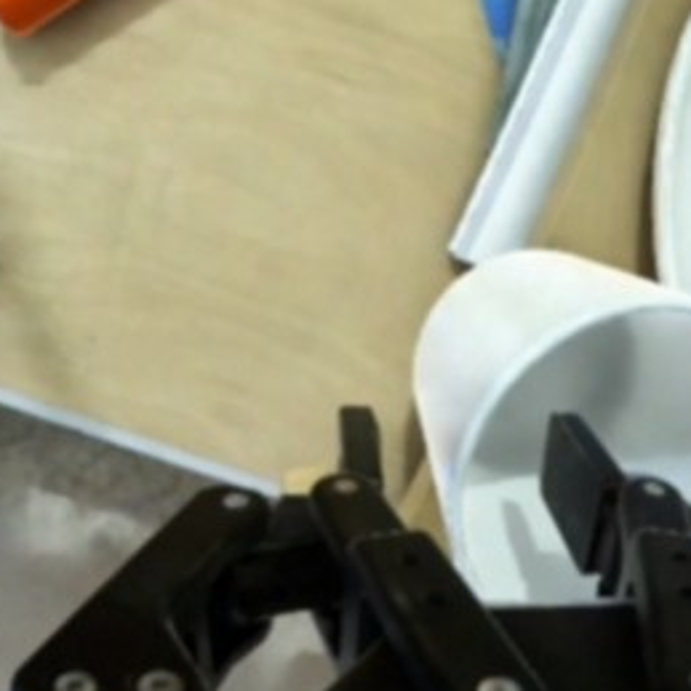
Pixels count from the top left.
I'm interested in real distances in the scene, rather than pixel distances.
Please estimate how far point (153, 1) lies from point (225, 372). Approx. 14.5cm.
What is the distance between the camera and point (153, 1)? Approx. 25.1cm.
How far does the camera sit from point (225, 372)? Approx. 29.4cm.
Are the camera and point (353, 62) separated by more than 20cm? Yes.
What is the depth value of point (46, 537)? Approx. 40.9cm.
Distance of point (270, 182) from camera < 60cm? Yes.
